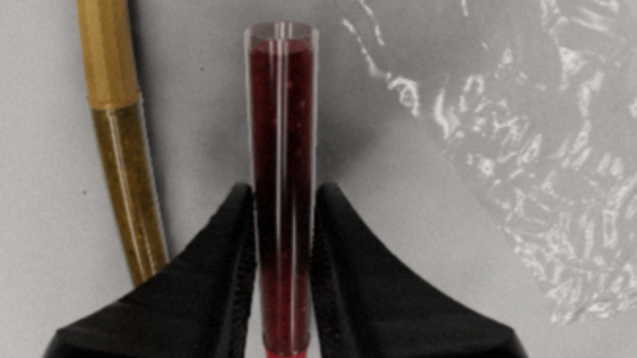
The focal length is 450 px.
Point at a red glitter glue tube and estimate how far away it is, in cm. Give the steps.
Position in the image: (278, 215)
Opposite edges: (252, 188), (313, 188)
Span in the image = 313 - 252 = 61 px
Actual span: about 1.4 cm
Distance from the camera = focal length * actual span / span in the image = 450 * 1.4 / 61 = 10.3 cm
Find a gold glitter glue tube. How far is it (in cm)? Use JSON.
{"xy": [137, 179], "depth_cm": 12.0}
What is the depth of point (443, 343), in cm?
5.0
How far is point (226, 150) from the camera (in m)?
0.132
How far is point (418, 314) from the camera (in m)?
0.060
